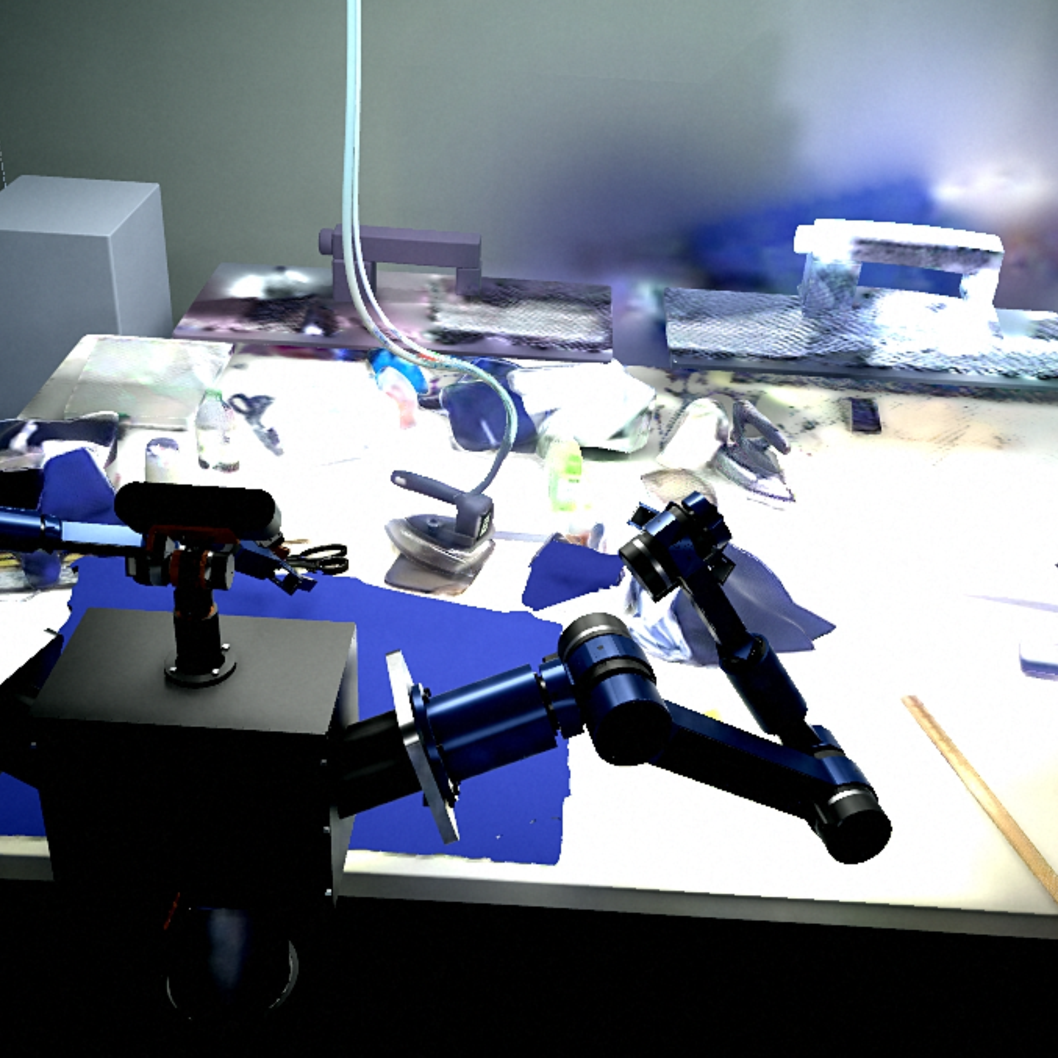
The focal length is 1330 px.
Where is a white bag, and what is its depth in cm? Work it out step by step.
Location: (599, 388)
Edge pixels: (528, 415), (654, 402)
Span in pixels = √((654 - 528)² + (415 - 402)²) = 127 px
Physical span ≈ 25.7 cm
Depth = focal length × physical span / span in pixels = 1330 × 25.7 / 127 = 269.1 cm
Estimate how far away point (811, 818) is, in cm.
145.0
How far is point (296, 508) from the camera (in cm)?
250.7
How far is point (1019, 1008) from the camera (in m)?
2.510
